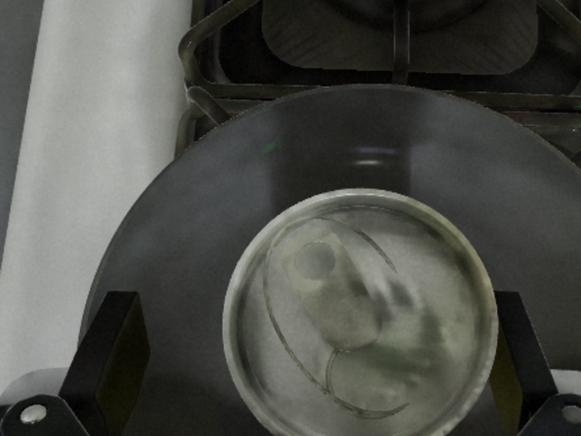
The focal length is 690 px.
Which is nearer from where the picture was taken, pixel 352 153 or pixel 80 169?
pixel 352 153

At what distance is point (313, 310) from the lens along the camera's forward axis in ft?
0.44

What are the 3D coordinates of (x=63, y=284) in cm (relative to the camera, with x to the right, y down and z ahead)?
(-10.4, 3.1, 32.5)

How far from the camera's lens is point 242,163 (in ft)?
0.91

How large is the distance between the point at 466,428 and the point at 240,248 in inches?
4.60

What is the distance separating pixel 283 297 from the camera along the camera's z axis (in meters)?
0.14

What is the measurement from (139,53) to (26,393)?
0.821ft

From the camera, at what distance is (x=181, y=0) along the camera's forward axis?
0.37m

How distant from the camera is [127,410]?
0.522 ft

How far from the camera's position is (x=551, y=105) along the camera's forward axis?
332mm

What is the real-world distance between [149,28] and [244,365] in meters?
0.27

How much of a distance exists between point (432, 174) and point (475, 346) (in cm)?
15.7

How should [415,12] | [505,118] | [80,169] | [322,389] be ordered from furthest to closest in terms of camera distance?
[415,12] > [80,169] > [505,118] > [322,389]

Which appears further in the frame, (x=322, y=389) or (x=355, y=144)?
(x=355, y=144)

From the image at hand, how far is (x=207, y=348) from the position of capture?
0.28 meters

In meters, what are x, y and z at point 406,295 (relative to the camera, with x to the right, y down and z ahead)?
(0.023, 0.016, 0.136)

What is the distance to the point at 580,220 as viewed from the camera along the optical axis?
0.838 ft

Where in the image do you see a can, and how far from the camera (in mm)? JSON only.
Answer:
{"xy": [364, 364], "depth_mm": 134}
